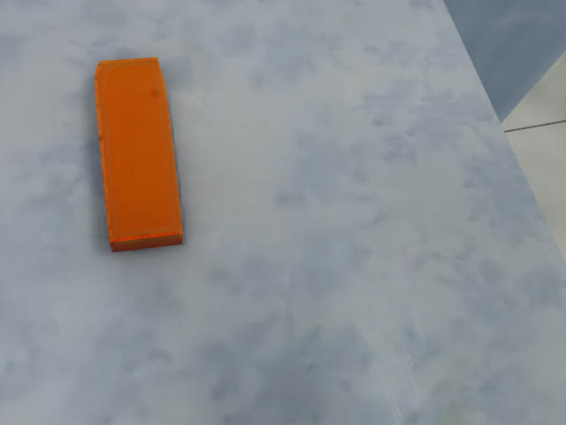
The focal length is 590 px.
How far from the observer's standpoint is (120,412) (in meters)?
0.22

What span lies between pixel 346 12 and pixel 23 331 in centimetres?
23.4

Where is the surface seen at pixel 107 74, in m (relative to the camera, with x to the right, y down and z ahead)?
(-0.081, -0.064, 0.272)

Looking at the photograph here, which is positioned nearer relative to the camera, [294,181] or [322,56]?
[294,181]

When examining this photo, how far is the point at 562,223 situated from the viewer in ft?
3.94

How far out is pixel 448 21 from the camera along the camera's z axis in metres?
0.34

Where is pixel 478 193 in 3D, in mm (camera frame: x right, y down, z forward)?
(98, -10, 294)

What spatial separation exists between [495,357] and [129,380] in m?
0.16

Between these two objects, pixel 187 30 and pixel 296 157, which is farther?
pixel 187 30

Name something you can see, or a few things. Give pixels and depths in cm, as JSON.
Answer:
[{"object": "orange block", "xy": [140, 155], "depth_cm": 25.7}]

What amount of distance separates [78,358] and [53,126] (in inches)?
4.25

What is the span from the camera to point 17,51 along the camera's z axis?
0.28m

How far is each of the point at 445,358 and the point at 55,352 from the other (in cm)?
16.1

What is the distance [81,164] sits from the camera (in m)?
0.26

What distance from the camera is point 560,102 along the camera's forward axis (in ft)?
4.41

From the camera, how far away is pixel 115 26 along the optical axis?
300 mm

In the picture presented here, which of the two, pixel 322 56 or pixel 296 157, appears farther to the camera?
pixel 322 56

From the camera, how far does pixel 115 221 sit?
0.793ft
